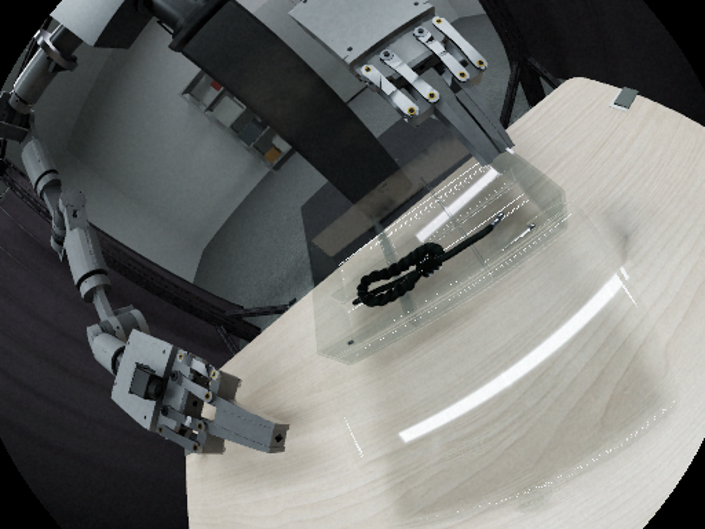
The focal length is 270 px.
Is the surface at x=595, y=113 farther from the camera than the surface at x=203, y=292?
no
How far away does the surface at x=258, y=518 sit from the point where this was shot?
It's 0.178 meters away.
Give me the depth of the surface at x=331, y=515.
Roughly 0.146 meters.
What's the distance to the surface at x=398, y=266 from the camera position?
The surface at x=398, y=266 sits about 0.181 meters away.
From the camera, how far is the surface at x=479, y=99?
Estimated at 0.157 meters.
